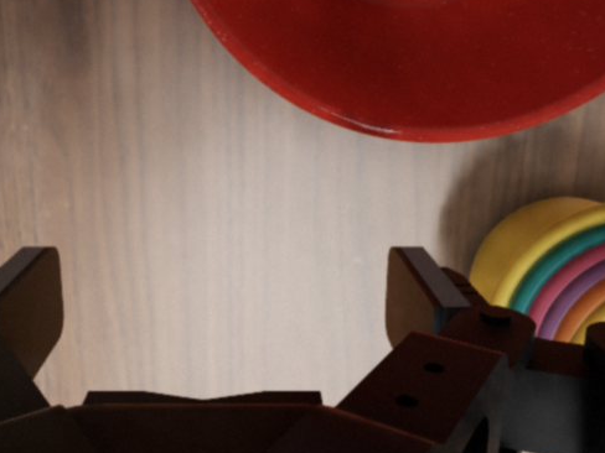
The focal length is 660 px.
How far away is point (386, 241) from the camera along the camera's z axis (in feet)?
0.84

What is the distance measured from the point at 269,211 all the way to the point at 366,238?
39mm

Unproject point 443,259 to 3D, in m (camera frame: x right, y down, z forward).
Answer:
(0.054, 0.013, 0.260)

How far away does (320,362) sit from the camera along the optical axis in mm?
268

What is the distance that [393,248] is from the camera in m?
0.15

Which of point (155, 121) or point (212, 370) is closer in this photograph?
point (155, 121)

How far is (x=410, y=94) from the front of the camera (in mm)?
204

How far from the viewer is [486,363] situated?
0.08 metres

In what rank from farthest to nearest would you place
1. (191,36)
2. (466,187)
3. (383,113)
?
(466,187)
(191,36)
(383,113)

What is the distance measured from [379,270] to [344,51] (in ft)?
0.29

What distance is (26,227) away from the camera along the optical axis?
0.803ft

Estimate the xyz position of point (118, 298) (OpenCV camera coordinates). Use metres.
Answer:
(-0.073, 0.029, 0.255)

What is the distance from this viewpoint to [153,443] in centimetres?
7.5

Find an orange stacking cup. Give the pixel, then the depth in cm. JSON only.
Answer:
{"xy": [594, 301], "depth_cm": 19.2}

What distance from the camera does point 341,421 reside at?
0.214ft

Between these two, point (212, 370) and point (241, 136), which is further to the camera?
point (212, 370)

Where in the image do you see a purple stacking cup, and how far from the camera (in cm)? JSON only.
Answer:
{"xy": [554, 308], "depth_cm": 19.9}

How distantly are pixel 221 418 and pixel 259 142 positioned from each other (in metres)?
0.17

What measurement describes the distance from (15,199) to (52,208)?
0.01m
